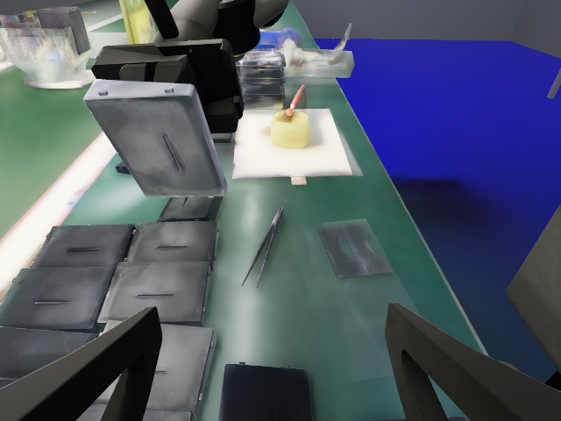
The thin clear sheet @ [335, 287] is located 188 millimetres from the end effector's fingertips.
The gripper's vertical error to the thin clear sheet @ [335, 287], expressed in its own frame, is 101 millimetres down.
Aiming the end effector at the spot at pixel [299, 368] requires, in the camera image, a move down.
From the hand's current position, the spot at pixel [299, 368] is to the right.
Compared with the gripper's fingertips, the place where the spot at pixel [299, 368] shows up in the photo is lower.
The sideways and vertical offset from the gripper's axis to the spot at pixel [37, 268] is 200 millimetres left and 82 millimetres down.
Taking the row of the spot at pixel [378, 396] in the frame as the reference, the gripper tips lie above it.
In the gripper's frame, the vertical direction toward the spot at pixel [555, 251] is down.
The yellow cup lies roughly 405 millimetres from the fingertips.
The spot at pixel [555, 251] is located 366 millimetres from the end effector's fingertips.
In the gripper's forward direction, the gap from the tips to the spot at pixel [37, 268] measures 153 millimetres.
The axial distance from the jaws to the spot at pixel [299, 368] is 76 millimetres.
